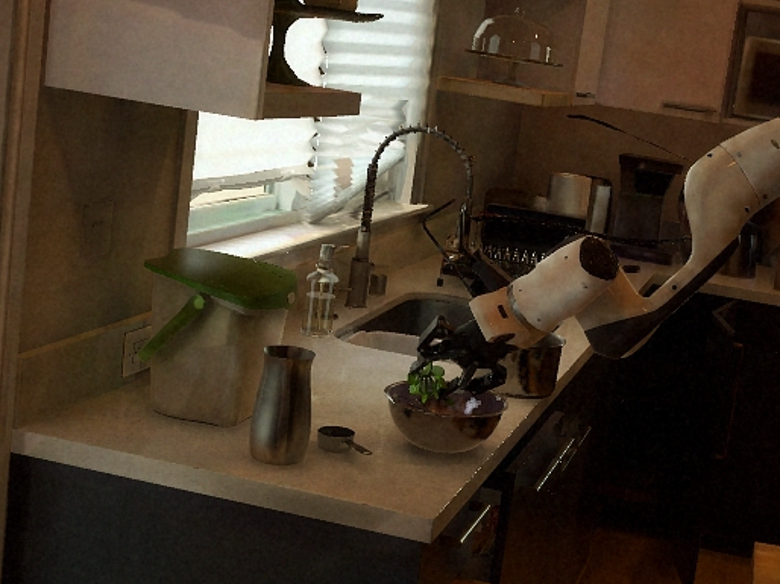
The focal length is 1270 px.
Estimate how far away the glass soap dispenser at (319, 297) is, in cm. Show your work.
Physical span ≈ 19.3 cm
Edge pixels: (312, 336), (330, 244)
Span in pixels = √((330 - 312)² + (336 - 244)²) = 94 px
Depth = focal length × physical span / span in pixels = 1270 × 19.3 / 94 = 260.8 cm
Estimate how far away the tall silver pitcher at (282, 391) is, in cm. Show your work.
Physical span ≈ 17.4 cm
Edge pixels: (278, 465), (285, 346)
Span in pixels = √((285 - 278)² + (465 - 346)²) = 119 px
Depth = focal length × physical span / span in pixels = 1270 × 17.4 / 119 = 185.7 cm
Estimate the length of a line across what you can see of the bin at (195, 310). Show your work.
Physical span ≈ 28.4 cm
Edge pixels: (193, 421), (225, 253)
Span in pixels = √((225 - 193)² + (421 - 253)²) = 171 px
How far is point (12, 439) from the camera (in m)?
1.822
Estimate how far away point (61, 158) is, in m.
1.839
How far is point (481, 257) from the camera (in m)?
1.829
